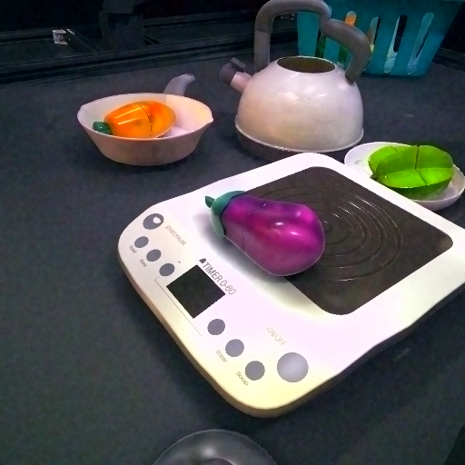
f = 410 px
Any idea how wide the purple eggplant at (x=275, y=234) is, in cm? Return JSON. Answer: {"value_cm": 3.5}
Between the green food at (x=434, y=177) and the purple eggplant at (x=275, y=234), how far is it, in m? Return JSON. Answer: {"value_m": 0.187}
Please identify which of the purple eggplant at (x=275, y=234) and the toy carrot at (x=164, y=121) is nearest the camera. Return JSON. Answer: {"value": "purple eggplant"}
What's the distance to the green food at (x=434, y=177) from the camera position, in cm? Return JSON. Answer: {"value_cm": 32.1}
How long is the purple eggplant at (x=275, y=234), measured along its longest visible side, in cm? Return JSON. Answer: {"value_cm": 6.5}
